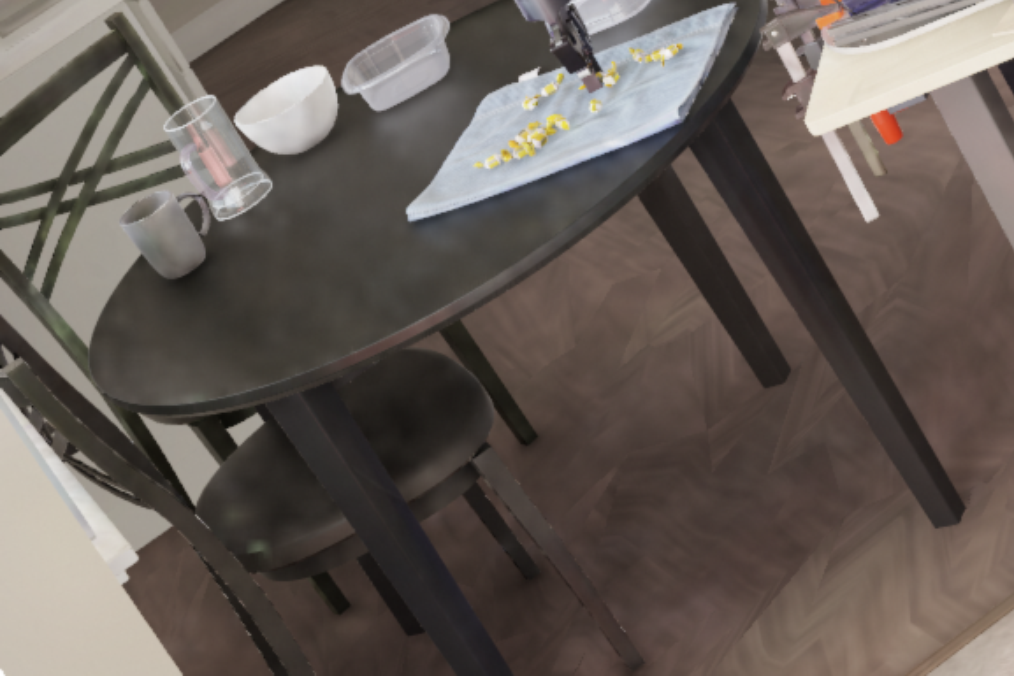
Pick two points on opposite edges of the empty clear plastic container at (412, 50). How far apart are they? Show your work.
Physical size ≈ 16.3 cm
Opposite edges: (349, 94), (444, 40)
Size in pixels = √((444 − 349)² + (94 − 40)²) = 109 px
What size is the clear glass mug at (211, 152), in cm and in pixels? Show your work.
Physical size ≈ 18.3 cm
Opposite edges: (181, 107), (249, 208)
Size in pixels = √((249 − 181)² + (208 − 107)²) = 122 px
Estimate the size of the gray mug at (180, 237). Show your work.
Physical size ≈ 12.6 cm
Opposite edges: (148, 195), (200, 263)
Size in pixels = √((200 − 148)² + (263 − 195)²) = 86 px
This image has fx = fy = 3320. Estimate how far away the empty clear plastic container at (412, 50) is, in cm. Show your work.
Distance from the camera = focal length × physical size / size in pixels = 3320 × 16.3 / 109 = 496.5 cm
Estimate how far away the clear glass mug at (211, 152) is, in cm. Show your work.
Distance from the camera = focal length × physical size / size in pixels = 3320 × 18.3 / 122 = 498.0 cm
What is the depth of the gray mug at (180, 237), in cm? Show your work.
Distance from the camera = focal length × physical size / size in pixels = 3320 × 12.6 / 86 = 486.4 cm
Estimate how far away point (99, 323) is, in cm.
472.4
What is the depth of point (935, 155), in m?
5.68
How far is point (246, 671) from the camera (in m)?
5.28
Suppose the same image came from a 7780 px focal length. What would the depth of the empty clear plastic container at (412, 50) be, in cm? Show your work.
Distance from the camera = focal length × physical size / size in pixels = 7780 × 16.3 / 109 = 1163.4 cm
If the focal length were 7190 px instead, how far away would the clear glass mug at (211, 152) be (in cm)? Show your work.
Distance from the camera = focal length × physical size / size in pixels = 7190 × 18.3 / 122 = 1078.5 cm
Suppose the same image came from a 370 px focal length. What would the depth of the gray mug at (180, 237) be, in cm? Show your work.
Distance from the camera = focal length × physical size / size in pixels = 370 × 12.6 / 86 = 54.2 cm
